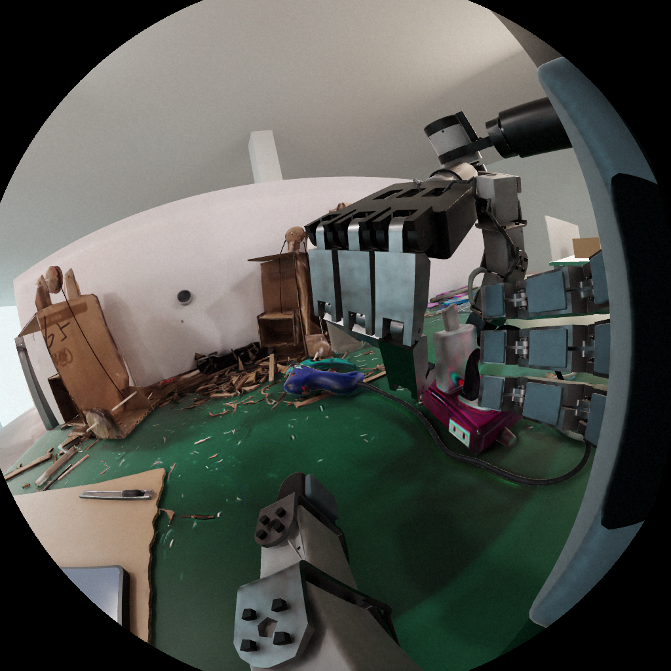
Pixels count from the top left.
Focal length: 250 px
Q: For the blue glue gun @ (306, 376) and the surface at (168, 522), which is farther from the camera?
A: Given the blue glue gun @ (306, 376) and the surface at (168, 522), the farther one from the lens is the blue glue gun @ (306, 376).
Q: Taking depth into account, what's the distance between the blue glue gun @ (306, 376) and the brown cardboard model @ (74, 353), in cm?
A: From the blue glue gun @ (306, 376) to the brown cardboard model @ (74, 353) it is 44.4 cm.
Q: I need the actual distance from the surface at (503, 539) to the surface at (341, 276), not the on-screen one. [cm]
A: The Euclidean distance from the surface at (503, 539) to the surface at (341, 276) measures 20.1 cm.
